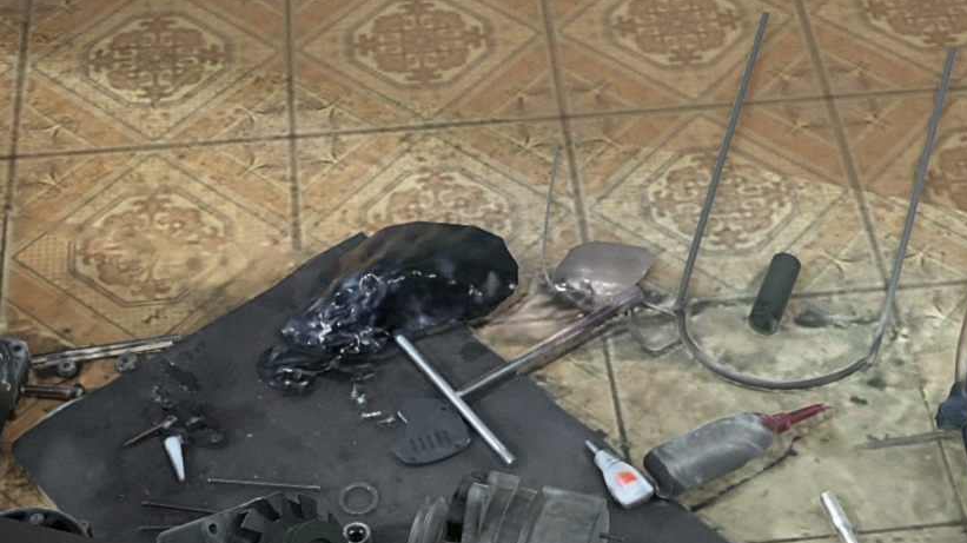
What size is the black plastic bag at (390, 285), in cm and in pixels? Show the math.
Physical size: about 24.0 cm
Opposite edges: (285, 321), (507, 247)
Size in the image = sqrt((507 - 285)^2 + (321 - 247)^2) = 234 px
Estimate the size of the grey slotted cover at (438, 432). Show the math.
Physical size: about 6.0 cm
Opposite edges: (405, 431), (468, 434)
Size in the image = sqrt((468 - 405)^2 + (434 - 431)^2) = 63 px
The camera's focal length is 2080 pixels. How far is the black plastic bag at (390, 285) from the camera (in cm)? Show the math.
Distance from the camera = focal length * physical size / size in the image = 2080 * 24.0 / 234 = 213.3 cm
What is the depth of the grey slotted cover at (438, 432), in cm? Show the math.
Distance from the camera = focal length * physical size / size in the image = 2080 * 6.0 / 63 = 198.1 cm
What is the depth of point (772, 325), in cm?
208.0
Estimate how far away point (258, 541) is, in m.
1.754
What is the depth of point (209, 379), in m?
2.018
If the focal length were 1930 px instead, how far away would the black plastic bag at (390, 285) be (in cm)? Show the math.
Distance from the camera = focal length * physical size / size in the image = 1930 * 24.0 / 234 = 197.9 cm
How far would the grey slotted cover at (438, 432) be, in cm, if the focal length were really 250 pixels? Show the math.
Distance from the camera = focal length * physical size / size in the image = 250 * 6.0 / 63 = 23.8 cm
